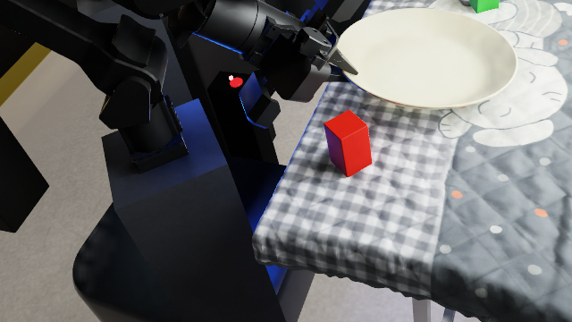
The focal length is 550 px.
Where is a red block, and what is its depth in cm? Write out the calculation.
Location: (347, 146)
Edge pixels: (343, 112), (354, 173)
Span in the image = sqrt((354 - 343)**2 + (173 - 112)**2) = 62 px
True span ~ 6.5 cm
Depth = focal length * true span / span in the image = 550 * 6.5 / 62 = 57.7 cm
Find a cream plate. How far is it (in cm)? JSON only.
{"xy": [399, 44], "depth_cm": 68.6}
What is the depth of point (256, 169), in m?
1.338
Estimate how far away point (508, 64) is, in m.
0.606
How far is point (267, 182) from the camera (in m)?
1.301
